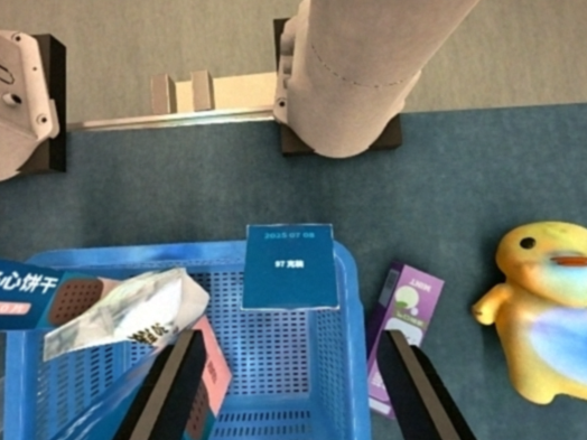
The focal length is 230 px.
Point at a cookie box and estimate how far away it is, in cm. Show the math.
Pixel: (301, 258)
Opposite edges: (244, 267), (336, 267)
Apparent size = 336 - 244 = 92 px
Physical size: about 5.2 cm
Distance = focal length * physical size / apparent size = 230 * 5.2 / 92 = 13.0 cm
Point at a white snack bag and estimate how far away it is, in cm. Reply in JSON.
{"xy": [134, 319], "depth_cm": 21.4}
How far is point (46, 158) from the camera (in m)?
0.320
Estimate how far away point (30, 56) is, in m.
0.328
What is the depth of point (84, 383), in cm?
27.5
